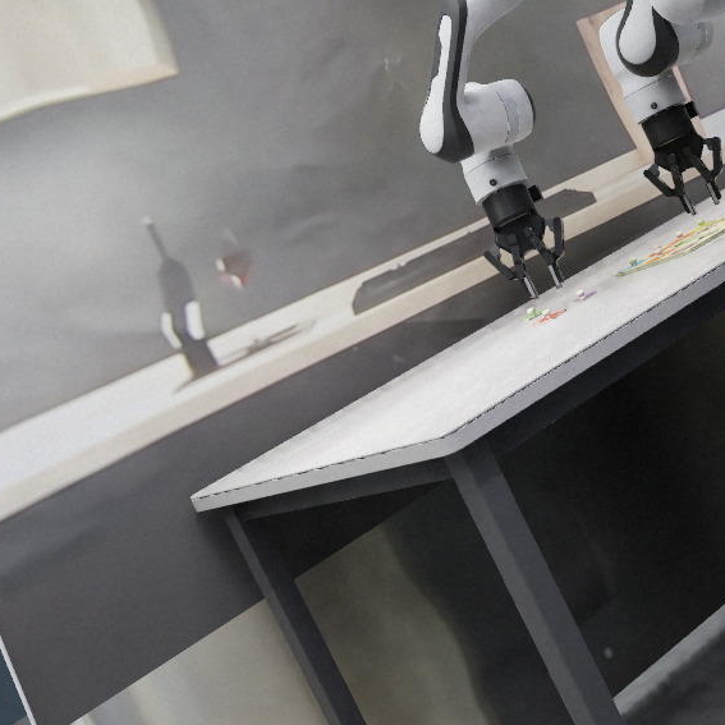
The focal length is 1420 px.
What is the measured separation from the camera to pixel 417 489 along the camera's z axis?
7.893 ft

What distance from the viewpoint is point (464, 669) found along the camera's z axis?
2395 mm

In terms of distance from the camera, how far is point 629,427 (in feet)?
8.799

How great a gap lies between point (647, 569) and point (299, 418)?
2.544 feet

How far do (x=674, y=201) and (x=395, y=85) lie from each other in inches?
26.54

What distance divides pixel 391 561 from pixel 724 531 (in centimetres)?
77.4

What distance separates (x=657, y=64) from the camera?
216.6 cm

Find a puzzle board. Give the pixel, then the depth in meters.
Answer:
(712, 234), 2.147 meters

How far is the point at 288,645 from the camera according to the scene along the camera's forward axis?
2229 mm

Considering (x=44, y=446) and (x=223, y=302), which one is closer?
(x=44, y=446)

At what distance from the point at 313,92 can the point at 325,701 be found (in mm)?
1016

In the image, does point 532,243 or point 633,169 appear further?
point 633,169

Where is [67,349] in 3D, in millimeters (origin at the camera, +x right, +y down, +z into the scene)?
(-442, -19, 2117)

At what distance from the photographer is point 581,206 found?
8.897ft

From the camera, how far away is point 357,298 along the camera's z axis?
7.895 feet

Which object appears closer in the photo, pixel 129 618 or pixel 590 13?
pixel 129 618

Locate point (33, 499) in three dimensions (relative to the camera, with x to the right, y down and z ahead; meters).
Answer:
(-0.476, 0.198, 2.052)

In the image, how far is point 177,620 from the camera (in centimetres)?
213.8
